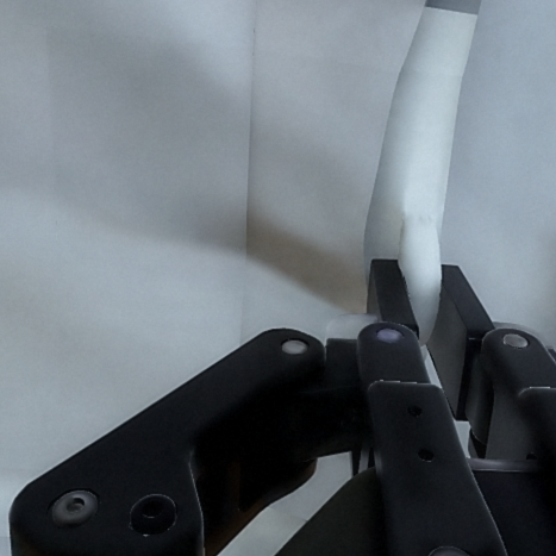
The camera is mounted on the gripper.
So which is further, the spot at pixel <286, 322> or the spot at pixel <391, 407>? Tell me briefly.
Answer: The spot at pixel <286, 322>, I'd say.
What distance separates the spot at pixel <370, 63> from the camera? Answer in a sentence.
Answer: It's 6.2 in away.
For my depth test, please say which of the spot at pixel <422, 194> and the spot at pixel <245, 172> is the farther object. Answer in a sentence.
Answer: It's the spot at pixel <245, 172>.
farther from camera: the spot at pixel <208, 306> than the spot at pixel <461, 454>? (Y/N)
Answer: Y
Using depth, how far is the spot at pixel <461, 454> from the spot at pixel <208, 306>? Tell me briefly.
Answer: Looks like 5.3 in.
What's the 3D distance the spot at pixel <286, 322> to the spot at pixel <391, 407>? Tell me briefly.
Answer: Close to 4.3 in.
